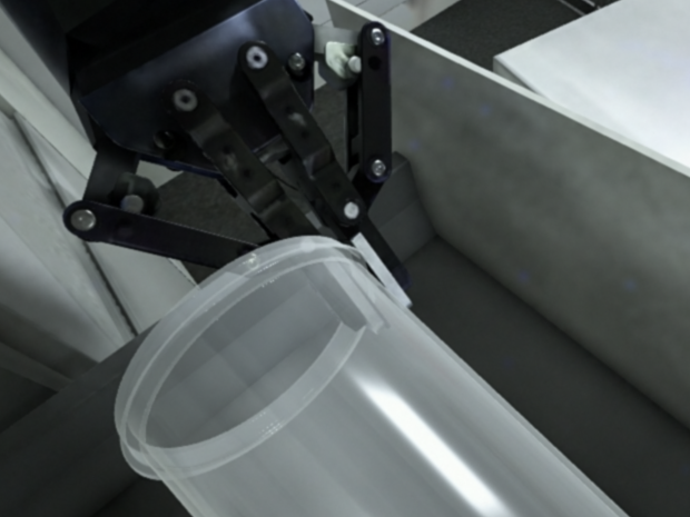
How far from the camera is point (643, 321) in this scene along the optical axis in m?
0.197

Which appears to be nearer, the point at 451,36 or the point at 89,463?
the point at 89,463

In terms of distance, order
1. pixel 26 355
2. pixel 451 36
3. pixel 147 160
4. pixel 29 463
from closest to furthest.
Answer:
pixel 147 160 → pixel 29 463 → pixel 26 355 → pixel 451 36

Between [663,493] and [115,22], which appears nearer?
[115,22]

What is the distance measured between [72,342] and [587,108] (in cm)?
36.0

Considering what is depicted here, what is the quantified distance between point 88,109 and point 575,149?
16.1 centimetres

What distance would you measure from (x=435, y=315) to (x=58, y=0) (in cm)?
23.5

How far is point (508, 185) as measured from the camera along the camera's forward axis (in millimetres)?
221

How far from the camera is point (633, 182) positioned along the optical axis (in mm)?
153

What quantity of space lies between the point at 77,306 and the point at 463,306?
270mm

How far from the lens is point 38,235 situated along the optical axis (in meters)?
0.420

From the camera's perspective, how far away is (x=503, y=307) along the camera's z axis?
11.43 inches

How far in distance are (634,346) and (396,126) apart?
0.180 metres

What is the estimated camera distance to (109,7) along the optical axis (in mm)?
138

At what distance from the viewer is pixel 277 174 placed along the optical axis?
151.8cm

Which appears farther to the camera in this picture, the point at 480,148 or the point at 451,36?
the point at 451,36

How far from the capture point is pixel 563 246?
21.3cm

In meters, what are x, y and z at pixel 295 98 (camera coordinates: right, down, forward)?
(-0.014, -0.053, 0.162)

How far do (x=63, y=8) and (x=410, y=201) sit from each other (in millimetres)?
219

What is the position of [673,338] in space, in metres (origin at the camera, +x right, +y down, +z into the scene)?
(0.145, 0.035, 0.186)

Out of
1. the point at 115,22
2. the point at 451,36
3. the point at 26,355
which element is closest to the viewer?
the point at 115,22

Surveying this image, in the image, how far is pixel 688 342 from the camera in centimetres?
18.0

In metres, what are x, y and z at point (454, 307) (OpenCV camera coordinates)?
(0.074, 0.032, 0.301)
